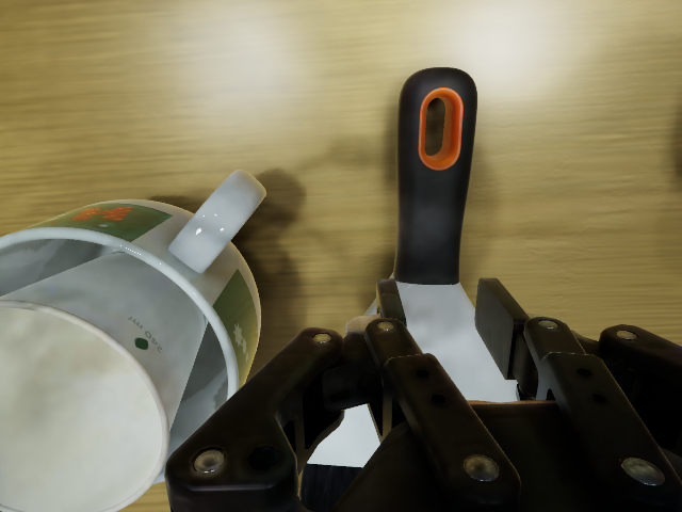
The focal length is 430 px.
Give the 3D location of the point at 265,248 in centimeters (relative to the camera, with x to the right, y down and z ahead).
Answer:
(-4.3, -0.5, 24.5)

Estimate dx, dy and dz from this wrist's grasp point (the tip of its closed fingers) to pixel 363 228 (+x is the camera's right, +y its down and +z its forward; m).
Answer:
(-0.024, -0.033, 0.070)

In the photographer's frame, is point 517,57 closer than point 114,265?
No

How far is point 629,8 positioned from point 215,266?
0.23m

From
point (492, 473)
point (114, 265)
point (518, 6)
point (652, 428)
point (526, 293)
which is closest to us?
point (492, 473)

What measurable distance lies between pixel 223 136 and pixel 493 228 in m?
0.15

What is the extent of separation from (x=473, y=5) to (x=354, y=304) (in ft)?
0.54

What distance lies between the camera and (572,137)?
22.3 centimetres

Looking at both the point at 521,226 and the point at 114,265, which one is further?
the point at 521,226

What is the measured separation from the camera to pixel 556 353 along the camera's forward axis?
0.10 meters

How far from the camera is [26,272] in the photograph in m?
0.20

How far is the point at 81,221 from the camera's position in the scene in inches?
6.31

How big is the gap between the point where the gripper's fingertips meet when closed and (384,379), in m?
0.07

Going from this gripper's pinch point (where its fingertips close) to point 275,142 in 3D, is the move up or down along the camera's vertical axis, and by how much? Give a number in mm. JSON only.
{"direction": "up", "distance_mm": 77}

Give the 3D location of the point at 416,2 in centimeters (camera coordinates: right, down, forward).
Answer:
(3.6, -12.0, 20.4)

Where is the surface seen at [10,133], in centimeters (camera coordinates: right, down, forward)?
(-17.4, -6.4, 22.6)

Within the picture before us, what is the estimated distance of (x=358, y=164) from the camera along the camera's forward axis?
229 mm

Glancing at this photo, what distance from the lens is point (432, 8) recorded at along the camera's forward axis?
20.5cm

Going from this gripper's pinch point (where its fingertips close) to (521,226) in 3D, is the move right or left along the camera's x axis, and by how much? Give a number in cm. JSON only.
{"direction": "right", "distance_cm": 6.4}

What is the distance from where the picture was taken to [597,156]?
0.23 meters

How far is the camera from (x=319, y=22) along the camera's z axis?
20.7 centimetres

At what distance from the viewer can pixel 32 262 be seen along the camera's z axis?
0.670 ft

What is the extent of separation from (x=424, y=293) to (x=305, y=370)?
12.7cm

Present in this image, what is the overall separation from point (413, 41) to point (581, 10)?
8.0 centimetres

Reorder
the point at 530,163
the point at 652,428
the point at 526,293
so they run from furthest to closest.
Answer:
1. the point at 526,293
2. the point at 530,163
3. the point at 652,428

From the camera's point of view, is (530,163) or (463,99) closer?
(463,99)

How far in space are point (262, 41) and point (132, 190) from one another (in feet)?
0.34
